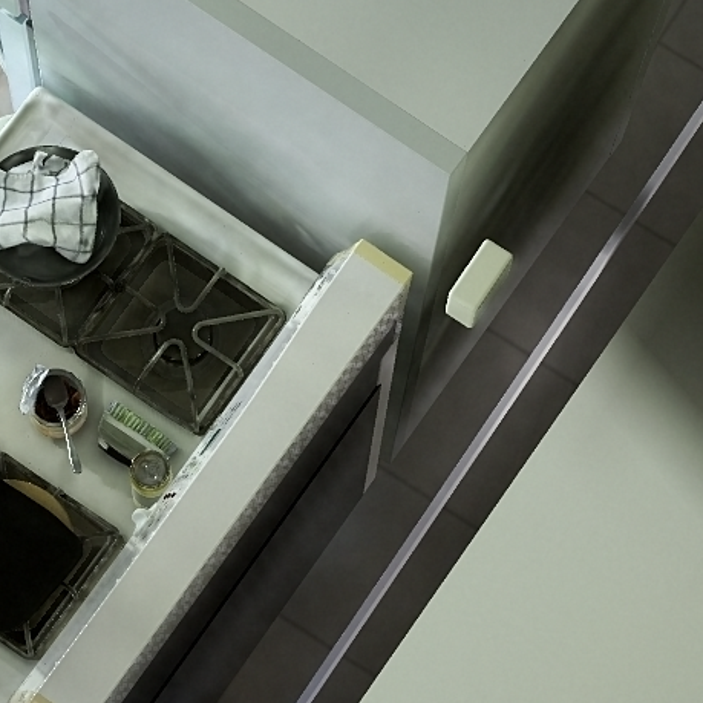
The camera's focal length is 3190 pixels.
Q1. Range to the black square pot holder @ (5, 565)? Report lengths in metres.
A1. 4.34

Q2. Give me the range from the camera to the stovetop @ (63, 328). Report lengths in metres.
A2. 4.46

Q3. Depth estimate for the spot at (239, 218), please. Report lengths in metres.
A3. 4.65

